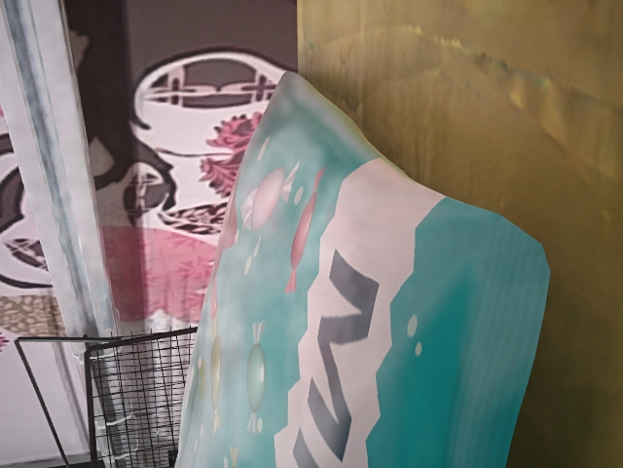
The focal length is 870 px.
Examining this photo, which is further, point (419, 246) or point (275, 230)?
point (275, 230)

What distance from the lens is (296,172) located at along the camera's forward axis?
0.132 meters

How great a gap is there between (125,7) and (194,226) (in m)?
0.193

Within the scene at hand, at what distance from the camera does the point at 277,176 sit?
5.54 inches

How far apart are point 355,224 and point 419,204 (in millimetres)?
13

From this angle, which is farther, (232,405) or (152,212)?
(152,212)

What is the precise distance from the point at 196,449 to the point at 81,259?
13.77 inches

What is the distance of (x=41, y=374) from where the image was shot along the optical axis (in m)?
0.689

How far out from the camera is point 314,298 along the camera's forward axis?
0.105 metres

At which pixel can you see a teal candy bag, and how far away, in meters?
[379, 299], 0.086 meters

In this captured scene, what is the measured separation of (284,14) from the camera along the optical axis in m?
0.410

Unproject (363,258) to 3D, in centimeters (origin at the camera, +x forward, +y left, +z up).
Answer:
(9.1, -0.5, -0.3)

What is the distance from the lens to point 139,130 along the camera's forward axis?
0.459 metres

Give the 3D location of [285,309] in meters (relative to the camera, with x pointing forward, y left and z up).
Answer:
(0.117, 0.003, -0.010)

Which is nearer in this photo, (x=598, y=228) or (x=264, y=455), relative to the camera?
(x=598, y=228)

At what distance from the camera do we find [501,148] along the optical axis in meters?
0.102

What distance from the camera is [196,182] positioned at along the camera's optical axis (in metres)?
0.512

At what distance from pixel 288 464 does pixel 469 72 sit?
0.176ft
